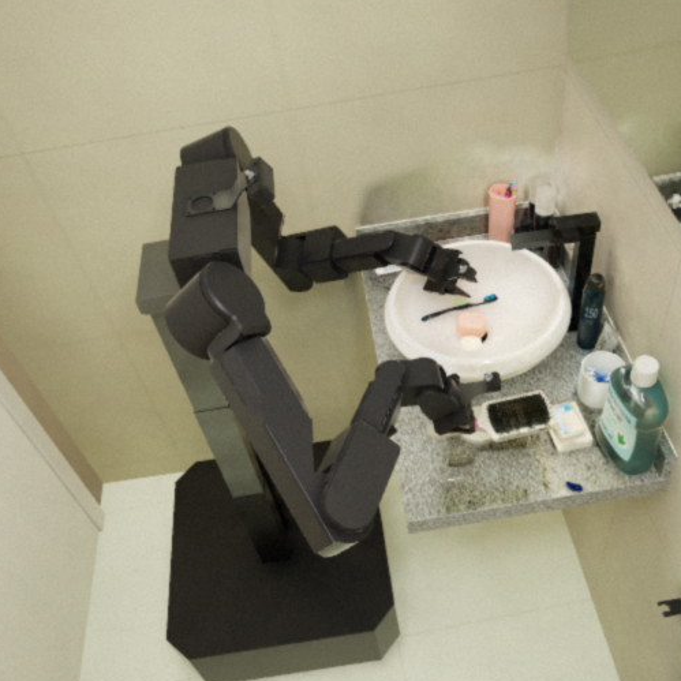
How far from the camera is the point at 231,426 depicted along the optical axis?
161.3 centimetres

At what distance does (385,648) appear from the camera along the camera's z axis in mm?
2051

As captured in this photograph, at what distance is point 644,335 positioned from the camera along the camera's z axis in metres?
1.393

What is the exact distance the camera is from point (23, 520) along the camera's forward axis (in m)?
1.998

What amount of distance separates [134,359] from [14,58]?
3.011 feet

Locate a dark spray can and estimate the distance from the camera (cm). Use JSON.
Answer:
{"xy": [586, 324], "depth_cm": 155.6}

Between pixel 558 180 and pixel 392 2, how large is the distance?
1.908 feet

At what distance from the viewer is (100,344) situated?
2.121 metres

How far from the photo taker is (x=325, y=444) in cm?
231.4

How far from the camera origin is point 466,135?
171.4 cm

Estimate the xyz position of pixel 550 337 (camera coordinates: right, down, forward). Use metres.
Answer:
(0.411, -0.005, 1.467)

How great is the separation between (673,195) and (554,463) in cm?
54.7

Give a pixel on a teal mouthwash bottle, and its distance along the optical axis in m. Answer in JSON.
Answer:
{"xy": [635, 423], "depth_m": 1.286}

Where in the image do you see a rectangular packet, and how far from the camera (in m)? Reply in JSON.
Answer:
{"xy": [575, 425], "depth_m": 1.443}

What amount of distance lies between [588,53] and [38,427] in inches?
67.50

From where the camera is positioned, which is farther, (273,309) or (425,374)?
(273,309)

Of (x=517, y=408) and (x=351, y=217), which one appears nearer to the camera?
(x=517, y=408)

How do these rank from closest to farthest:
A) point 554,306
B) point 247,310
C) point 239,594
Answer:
1. point 247,310
2. point 554,306
3. point 239,594

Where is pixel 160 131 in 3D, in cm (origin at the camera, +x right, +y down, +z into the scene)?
(-39.6, -45.9, 164.8)

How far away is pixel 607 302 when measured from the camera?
5.143ft

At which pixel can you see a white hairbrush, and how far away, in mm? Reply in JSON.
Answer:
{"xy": [494, 416], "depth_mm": 1378}

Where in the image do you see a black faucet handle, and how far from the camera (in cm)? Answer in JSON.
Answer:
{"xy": [588, 223], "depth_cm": 143.3}
